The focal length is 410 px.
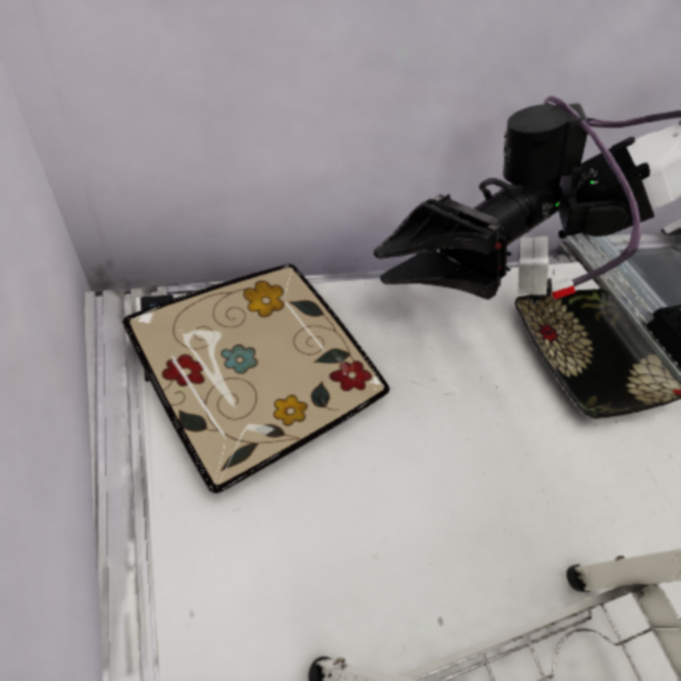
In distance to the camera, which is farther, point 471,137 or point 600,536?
point 471,137

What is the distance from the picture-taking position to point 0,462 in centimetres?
21.0

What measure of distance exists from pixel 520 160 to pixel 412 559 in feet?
1.32

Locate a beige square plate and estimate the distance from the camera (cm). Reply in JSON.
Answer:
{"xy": [241, 393], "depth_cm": 42.1}

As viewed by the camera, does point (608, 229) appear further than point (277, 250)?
No

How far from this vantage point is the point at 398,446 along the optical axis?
439mm

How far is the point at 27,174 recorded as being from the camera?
0.33 metres

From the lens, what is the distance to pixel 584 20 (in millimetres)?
423

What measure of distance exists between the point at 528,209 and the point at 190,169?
1.192 feet

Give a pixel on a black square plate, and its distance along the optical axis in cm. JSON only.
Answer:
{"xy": [631, 377], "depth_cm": 56.9}

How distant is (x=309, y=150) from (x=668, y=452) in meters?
0.58

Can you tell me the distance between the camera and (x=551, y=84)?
0.48 m

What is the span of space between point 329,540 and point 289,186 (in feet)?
1.27

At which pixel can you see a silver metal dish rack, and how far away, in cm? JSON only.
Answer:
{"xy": [667, 635], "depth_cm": 33.3}

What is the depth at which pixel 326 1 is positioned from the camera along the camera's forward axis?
343 mm

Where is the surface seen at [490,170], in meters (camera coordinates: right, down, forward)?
(0.207, -0.235, 0.564)

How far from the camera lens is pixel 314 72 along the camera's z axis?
0.39 metres

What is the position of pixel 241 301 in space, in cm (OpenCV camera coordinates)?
(-11.8, -4.7, 48.3)

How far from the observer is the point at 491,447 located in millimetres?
464

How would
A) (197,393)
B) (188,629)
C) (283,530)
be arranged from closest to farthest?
(188,629) < (283,530) < (197,393)
